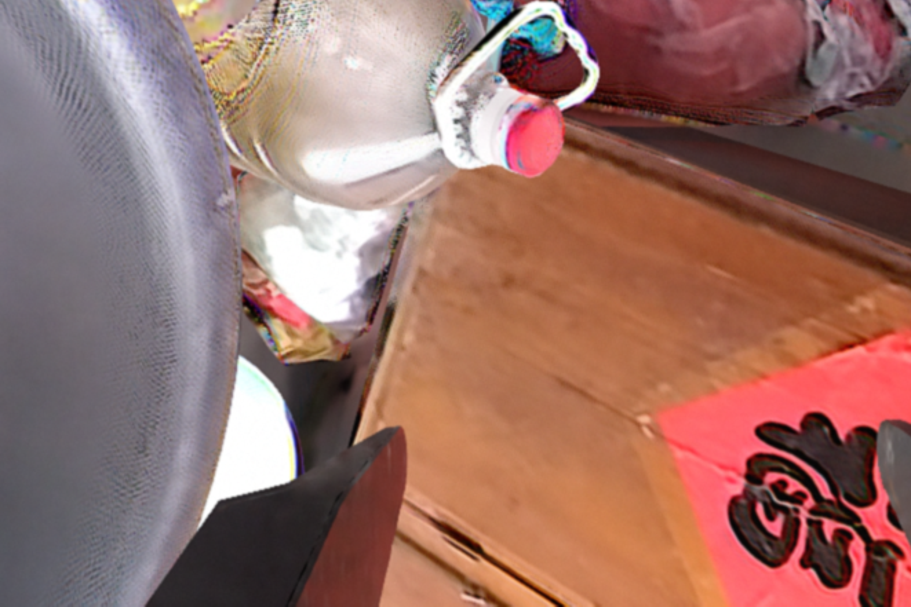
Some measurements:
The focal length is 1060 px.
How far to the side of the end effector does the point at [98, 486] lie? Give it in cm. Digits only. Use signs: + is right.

-15.1

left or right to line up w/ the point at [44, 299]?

left

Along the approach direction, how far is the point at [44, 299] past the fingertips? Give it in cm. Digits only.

16.9

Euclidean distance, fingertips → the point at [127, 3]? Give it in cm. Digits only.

17.1

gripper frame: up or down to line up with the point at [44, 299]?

down

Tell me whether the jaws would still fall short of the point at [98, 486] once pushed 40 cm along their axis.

nope

